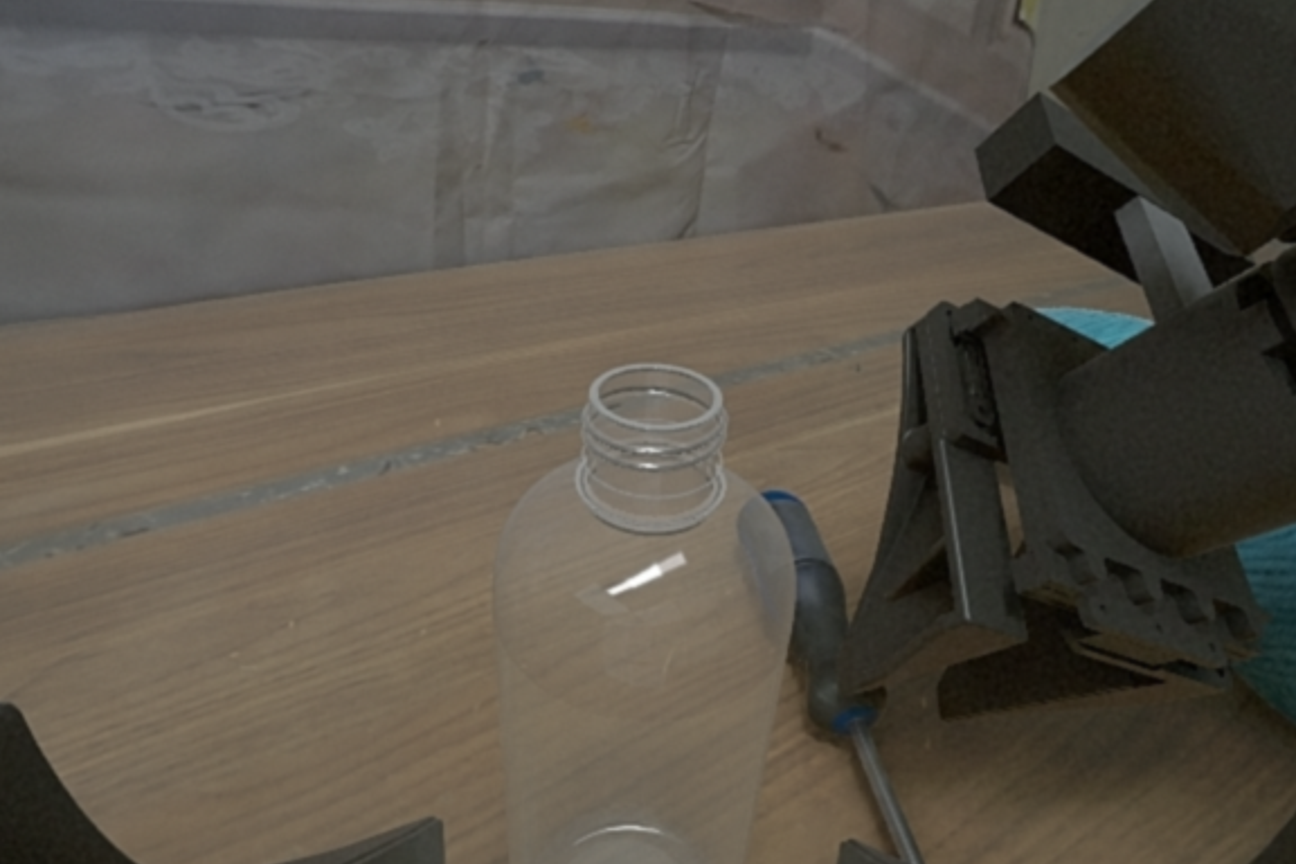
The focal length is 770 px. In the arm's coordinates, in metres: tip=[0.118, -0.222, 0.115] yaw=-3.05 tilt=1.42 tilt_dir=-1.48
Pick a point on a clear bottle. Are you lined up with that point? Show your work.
Clear bottle: pixel (669, 543)
Going straight down, the gripper lands: below the picture
Gap right in the picture ≈ 0.001 m
Gap up in the picture ≈ 0.022 m
Picture right, in the arm's axes = (cos(yaw), sin(yaw)) = (cos(-3.05), sin(-3.05)) = (-0.996, -0.091)
Picture up, in the arm's axes = (-sin(yaw), cos(yaw)) = (0.091, -0.996)
Move = gap right × picture right + gap up × picture up = 0.001 × (-0.996, -0.091) + 0.022 × (0.091, -0.996) = (0.001, -0.022) m
Target = tip + move = (0.118, -0.222) + (0.001, -0.022) = (0.119, -0.244) m
Length of the move = √(0.001² + (-0.022)²) = 0.022 m
Lined up (within 0.02 m)? 0.022 ≥ 0.02, so no
